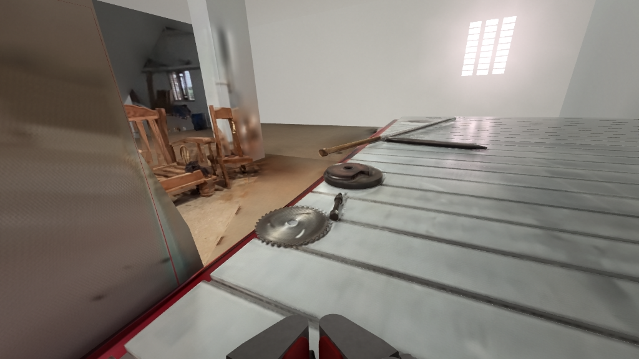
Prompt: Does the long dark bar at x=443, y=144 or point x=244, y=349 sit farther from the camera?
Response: long dark bar at x=443, y=144

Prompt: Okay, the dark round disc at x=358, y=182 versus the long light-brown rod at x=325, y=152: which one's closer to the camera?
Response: dark round disc

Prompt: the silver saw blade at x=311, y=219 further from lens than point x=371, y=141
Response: no

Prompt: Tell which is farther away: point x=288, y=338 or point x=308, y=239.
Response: point x=308, y=239

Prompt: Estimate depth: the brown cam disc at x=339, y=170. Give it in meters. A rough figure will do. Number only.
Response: 0.54

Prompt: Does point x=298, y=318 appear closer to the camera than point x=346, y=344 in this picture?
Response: no

